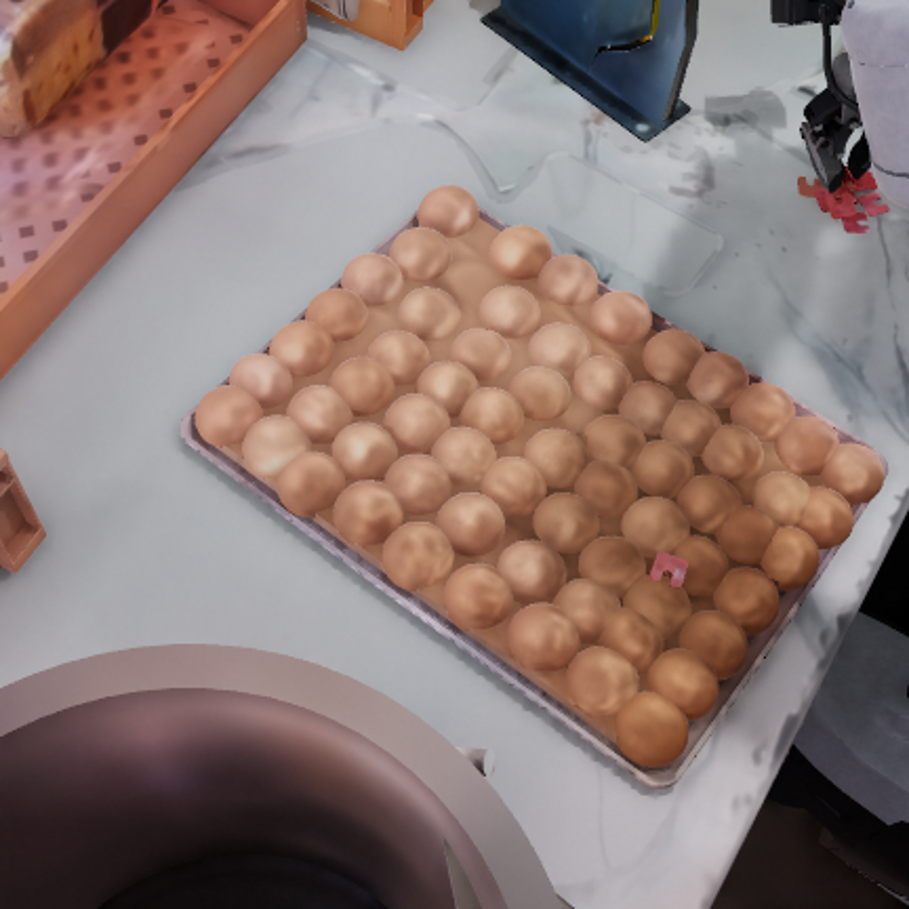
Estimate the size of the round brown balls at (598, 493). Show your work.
Actual span: about 42.1 cm
Opposite edges: (322, 292), (774, 622)
Apparent span = sqrt((774 - 322)^2 + (622 - 292)^2) = 560 px
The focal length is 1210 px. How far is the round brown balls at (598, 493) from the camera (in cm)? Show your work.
Depth = focal length * actual span / apparent span = 1210 * 42.1 / 560 = 91.0 cm
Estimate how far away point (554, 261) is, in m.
0.992
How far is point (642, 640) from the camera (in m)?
0.826
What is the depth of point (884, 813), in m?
1.240
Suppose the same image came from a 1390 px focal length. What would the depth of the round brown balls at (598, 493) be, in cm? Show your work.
Depth = focal length * actual span / apparent span = 1390 * 42.1 / 560 = 104.5 cm
